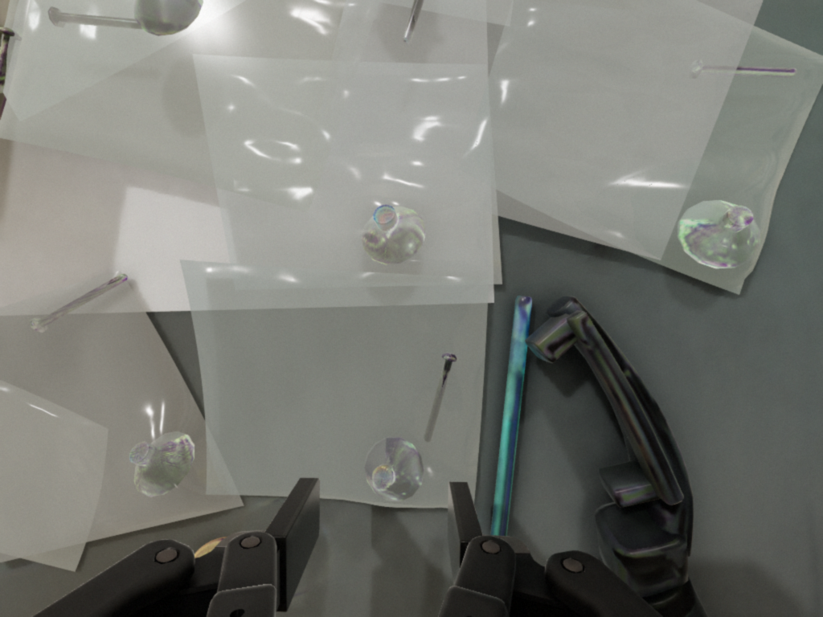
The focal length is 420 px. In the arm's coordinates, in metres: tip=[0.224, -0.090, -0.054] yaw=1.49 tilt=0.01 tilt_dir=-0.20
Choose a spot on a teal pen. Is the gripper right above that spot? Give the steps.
Teal pen: at (514, 386)
Going straight down, the gripper lands at: (387, 480)
Offset right in the picture ≈ 0.053 m
Offset up in the picture ≈ 0.037 m
Picture right, in the arm's axes = (cos(yaw), sin(yaw)) = (cos(1.49), sin(1.49)) = (0.081, 0.997)
Picture up, in the arm's axes = (-sin(yaw), cos(yaw)) = (-0.997, 0.081)
Move = offset right × picture right + offset up × picture up = 0.053 × (0.081, 0.997) + 0.037 × (-0.997, 0.081) = (-0.033, 0.056) m
Target = tip + move = (0.224, -0.090) + (-0.033, 0.056) = (0.191, -0.034) m
Length of the move = √((-0.033)² + 0.056²) = 0.065 m
Lined up (within 0.02 m)? 0.065 ≥ 0.02, so no
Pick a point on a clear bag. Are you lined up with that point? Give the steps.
Clear bag: at (730, 231)
Going straight down, the gripper lands at: (387, 480)
Offset right in the picture ≈ 0.131 m
Offset up in the picture ≈ 0.103 m
Picture right, in the arm's axes = (cos(yaw), sin(yaw)) = (cos(1.49), sin(1.49)) = (0.081, 0.997)
Picture up, in the arm's axes = (-sin(yaw), cos(yaw)) = (-0.997, 0.081)
Move = offset right × picture right + offset up × picture up = 0.131 × (0.081, 0.997) + 0.103 × (-0.997, 0.081) = (-0.092, 0.139) m
Target = tip + move = (0.224, -0.090) + (-0.092, 0.139) = (0.132, 0.049) m
Length of the move = √((-0.092)² + 0.139²) = 0.167 m
Lined up (within 0.02 m)? 0.167 ≥ 0.02, so no
